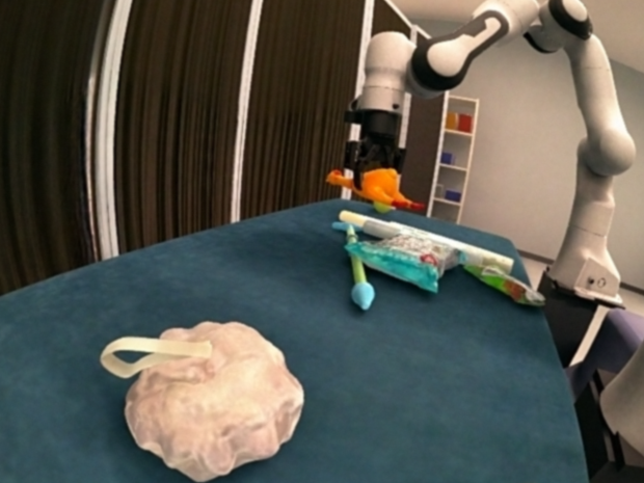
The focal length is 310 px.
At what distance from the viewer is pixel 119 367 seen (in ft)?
0.499

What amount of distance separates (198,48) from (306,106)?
0.496 m

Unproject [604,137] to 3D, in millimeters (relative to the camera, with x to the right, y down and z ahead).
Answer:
(571, -221, 409)

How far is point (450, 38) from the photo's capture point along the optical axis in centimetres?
42.5

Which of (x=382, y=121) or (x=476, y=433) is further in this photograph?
(x=382, y=121)

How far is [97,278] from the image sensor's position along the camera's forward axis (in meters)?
0.383

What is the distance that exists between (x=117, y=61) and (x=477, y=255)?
0.816 meters

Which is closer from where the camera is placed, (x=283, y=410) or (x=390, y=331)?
(x=283, y=410)

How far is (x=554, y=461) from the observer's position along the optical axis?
16.1 centimetres

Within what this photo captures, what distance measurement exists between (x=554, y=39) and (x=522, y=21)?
10.5cm

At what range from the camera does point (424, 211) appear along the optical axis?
2033 millimetres

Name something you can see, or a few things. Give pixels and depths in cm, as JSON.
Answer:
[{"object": "loofah", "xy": [248, 398], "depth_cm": 15.7}]

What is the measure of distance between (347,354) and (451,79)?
46.5 centimetres

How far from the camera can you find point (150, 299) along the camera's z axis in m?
0.358

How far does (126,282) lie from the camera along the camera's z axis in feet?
1.281

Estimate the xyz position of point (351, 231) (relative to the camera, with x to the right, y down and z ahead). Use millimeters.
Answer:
(68, -24, 702)

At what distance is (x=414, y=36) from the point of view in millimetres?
1422

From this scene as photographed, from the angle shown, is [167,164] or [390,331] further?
[167,164]
